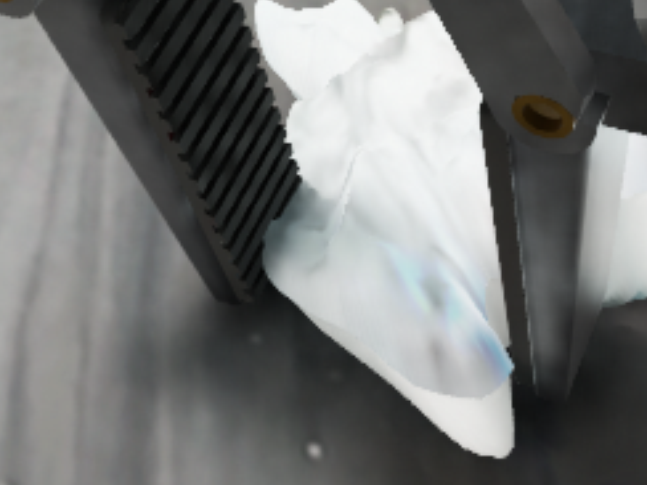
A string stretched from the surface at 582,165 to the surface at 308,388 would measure 71 mm.
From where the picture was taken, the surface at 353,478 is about 172 mm away.
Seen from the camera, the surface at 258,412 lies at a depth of 181 mm.
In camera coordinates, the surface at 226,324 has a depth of 194 mm.
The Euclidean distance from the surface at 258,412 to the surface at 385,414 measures 18 mm.
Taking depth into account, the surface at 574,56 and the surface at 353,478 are 82 mm apart.
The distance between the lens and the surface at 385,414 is 180 mm.
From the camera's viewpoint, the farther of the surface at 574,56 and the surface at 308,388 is the surface at 308,388.
